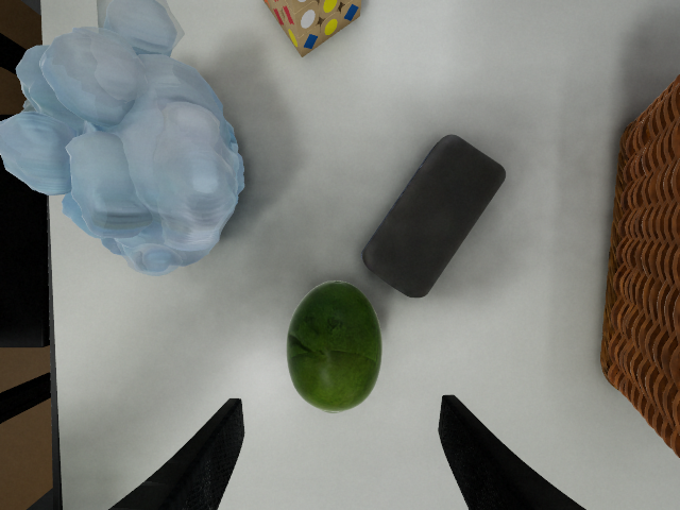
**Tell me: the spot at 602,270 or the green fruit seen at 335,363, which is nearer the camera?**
the green fruit seen at 335,363

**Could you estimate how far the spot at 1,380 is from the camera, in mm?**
962 mm

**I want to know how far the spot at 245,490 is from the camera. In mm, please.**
210 mm

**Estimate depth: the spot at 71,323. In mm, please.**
204 mm

